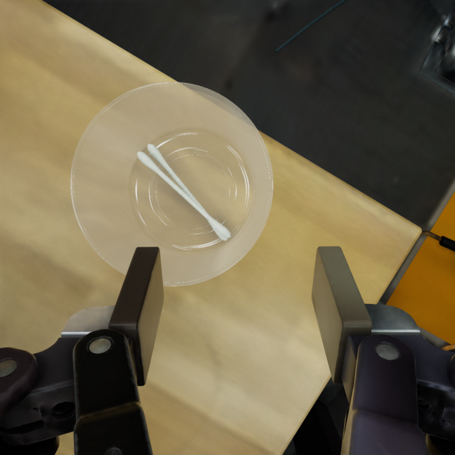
**Question:** How far laterally do the gripper fingers have to travel to be aligned with the cotton swab at pixel <151, 165> (centimeters)? Return JSON. Positive means right.
**Answer:** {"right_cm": -4.9}

**Question:** fingertips to the cotton swab at pixel <151, 165>, forward component along the gripper's axis only (centimeters)? Return JSON.
**Answer:** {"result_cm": 12.7}

**Question:** Is point <63, 32> positioned to the left or right of the gripper in this frame? Return JSON.
**Answer:** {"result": "left"}

**Question:** How far forward until the jaws are level with point <63, 32> (centimeters)? Return JSON.
**Answer:** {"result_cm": 18.8}

**Question:** In the wrist view, how should the gripper be shifted to sit in line with point <57, 123> (centimeters)? Return JSON. Use signs: + is right and up.
**Answer:** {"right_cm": -11.4, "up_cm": 0.5}

**Question:** is point <189, 359> more right than the gripper fingers
Return JSON.
**Answer:** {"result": false}

**Question:** In the gripper's frame of reference, is point <63, 32> up or down from the jaws' axis, and how much (centimeters)? Return JSON. Use signs: + is up.
**Answer:** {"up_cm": 5.7}

